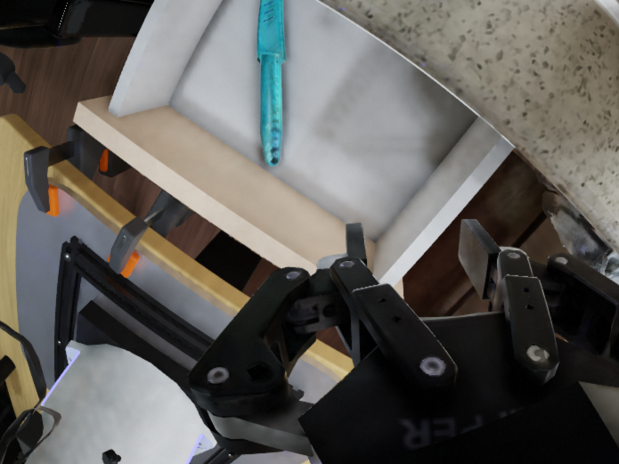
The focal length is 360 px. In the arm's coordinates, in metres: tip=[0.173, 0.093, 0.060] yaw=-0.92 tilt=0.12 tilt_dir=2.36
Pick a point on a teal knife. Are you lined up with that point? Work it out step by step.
Teal knife: at (268, 71)
Where the gripper would land: (400, 159)
Gap right in the image ≈ -0.109 m
Gap up in the image ≈ 0.080 m
Image right, in the arm's axes = (cos(yaw), sin(yaw)) = (cos(-0.92), sin(-0.92)) = (0.606, -0.796)
Image up, in the arm's axes = (-sin(yaw), cos(yaw)) = (0.796, 0.606)
Move = gap right × image right + gap up × image up = -0.109 × (0.606, -0.796) + 0.080 × (0.796, 0.606) = (-0.002, 0.135) m
New position = tip + move = (0.173, 0.093) + (-0.002, 0.135) = (0.171, 0.228) m
Length of the move = √((-0.002)² + 0.135²) = 0.135 m
Lined up (within 0.02 m)? 0.135 ≥ 0.02, so no
